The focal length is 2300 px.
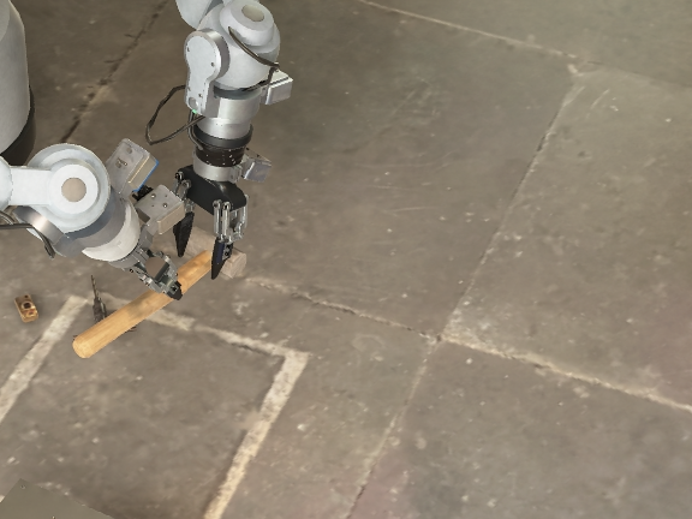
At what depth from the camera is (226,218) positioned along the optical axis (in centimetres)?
265.7

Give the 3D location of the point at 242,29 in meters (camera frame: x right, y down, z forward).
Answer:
(-0.115, -0.254, 2.534)

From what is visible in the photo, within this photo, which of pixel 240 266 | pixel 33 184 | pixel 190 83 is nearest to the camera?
pixel 33 184

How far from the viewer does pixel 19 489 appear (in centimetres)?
255.8

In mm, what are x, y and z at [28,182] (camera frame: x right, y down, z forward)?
(-334, -81, 2411)

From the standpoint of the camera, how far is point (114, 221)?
2504 mm

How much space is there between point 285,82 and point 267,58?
106mm

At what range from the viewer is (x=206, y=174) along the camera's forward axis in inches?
104.23

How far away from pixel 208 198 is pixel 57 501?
39.7 cm

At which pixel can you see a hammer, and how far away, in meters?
(88, 345), 2.641 meters

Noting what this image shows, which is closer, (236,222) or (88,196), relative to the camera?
(88,196)

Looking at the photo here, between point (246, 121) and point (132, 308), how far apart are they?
0.264 metres

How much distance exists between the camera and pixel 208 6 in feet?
8.569

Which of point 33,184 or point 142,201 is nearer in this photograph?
point 33,184

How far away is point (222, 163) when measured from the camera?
2.636m

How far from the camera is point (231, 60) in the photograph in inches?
99.98

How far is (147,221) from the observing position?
261.9 centimetres

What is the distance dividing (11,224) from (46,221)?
0.057 metres
